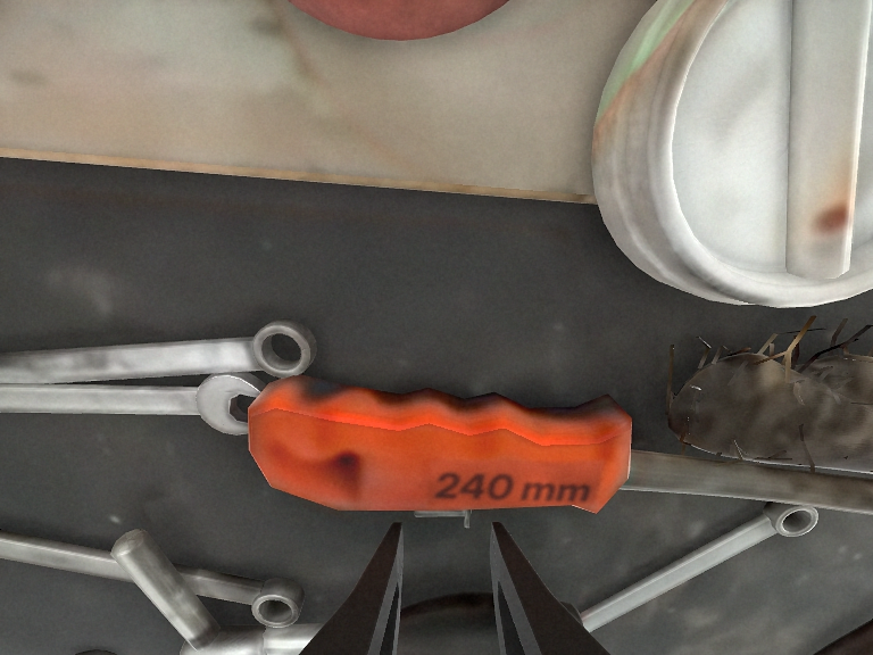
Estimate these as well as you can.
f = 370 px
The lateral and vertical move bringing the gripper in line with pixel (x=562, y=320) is 3.2 cm right and 6.8 cm up.
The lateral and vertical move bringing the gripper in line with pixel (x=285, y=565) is 5.7 cm left and 2.4 cm down.
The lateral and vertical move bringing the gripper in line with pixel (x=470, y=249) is 0.6 cm right and 8.8 cm up.
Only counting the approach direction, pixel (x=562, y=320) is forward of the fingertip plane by 1.0 cm.
